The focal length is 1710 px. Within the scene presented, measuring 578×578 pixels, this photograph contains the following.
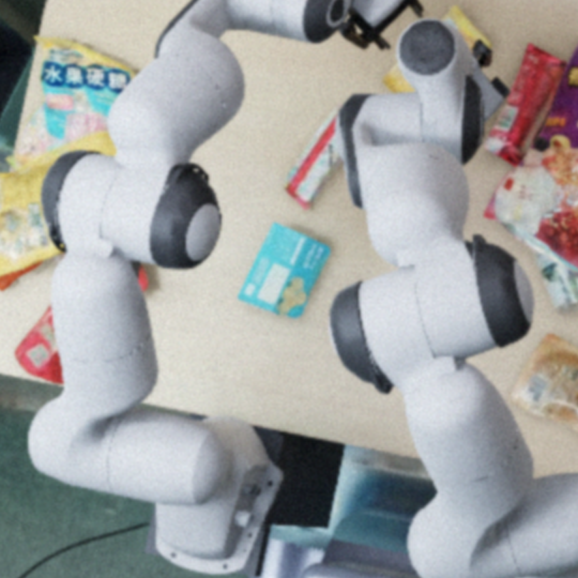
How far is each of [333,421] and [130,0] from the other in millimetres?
721

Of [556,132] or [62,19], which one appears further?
[62,19]

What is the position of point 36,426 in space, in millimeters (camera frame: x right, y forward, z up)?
(-309, 2128, -170)

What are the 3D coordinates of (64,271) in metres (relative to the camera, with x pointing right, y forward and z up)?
(-0.250, 1.946, 0.020)

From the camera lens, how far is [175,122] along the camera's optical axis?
194.4 centimetres

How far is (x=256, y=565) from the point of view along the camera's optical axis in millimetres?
2405

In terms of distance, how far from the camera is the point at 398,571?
8.210ft

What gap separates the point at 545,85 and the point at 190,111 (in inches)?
25.43

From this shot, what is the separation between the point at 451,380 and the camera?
175.5cm

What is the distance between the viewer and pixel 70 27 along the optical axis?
2654 millimetres

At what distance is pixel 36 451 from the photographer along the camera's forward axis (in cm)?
212.8

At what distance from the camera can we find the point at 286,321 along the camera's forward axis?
8.112 ft

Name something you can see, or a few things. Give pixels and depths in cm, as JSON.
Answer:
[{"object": "red snack packet", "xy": [524, 124], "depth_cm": 238.9}, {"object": "blue box", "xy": [299, 261], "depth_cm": 244.4}, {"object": "pale green packet", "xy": [563, 288], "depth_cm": 234.0}]

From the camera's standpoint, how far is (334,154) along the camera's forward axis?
8.129 ft

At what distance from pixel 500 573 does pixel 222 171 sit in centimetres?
85.1

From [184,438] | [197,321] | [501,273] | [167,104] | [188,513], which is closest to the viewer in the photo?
[501,273]

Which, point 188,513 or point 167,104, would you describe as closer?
point 167,104

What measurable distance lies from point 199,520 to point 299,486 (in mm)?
267
